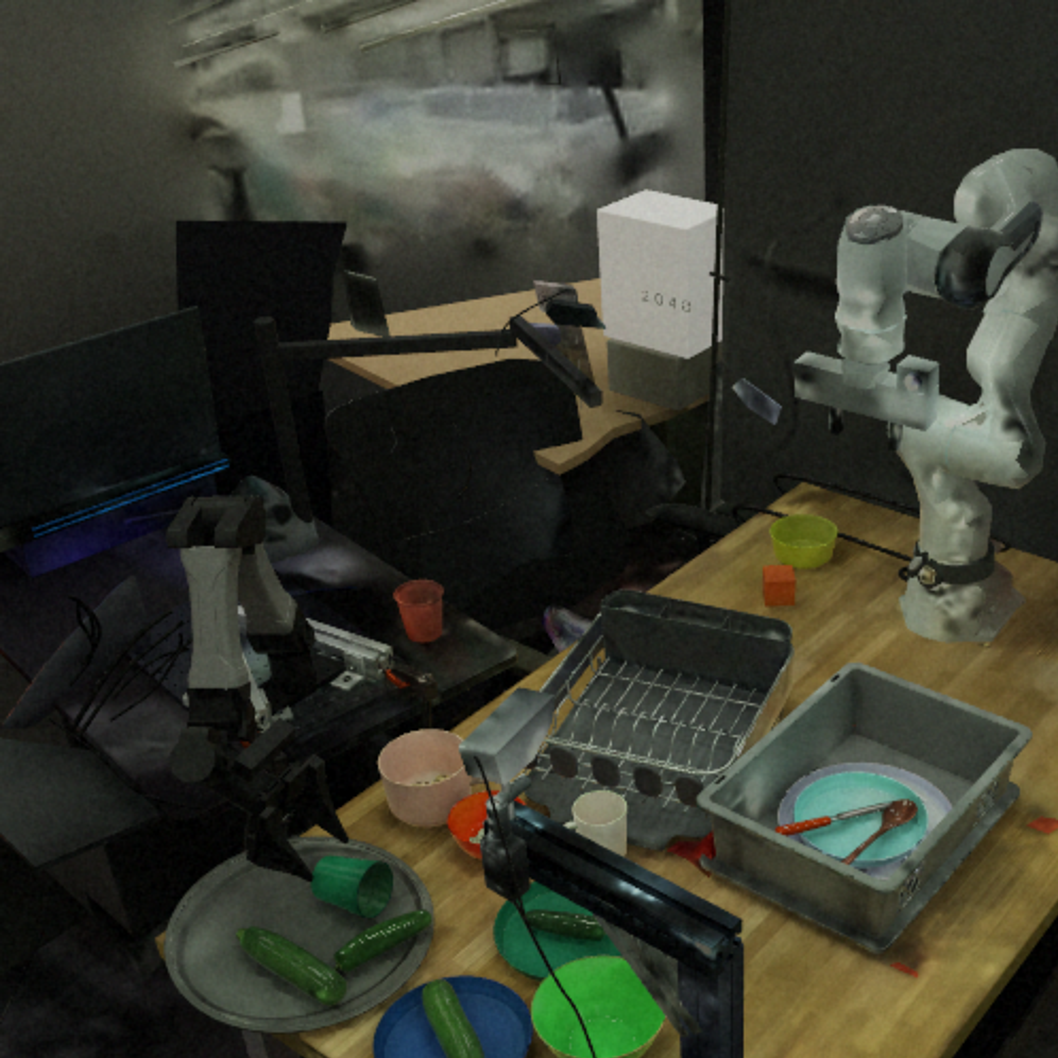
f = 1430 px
**How wide is the dish rack at x=697, y=636 from the gripper's point of view?**
0.12 m.

**How long is the dish rack at x=697, y=636, measured along its longest visible side?**
0.30 m.

**How far off is the gray bin at x=808, y=878 from whoever took this picture?**
1.81 m.

**Estimate the distance from the camera to the dish rack at x=697, y=636.**
2.15 m.

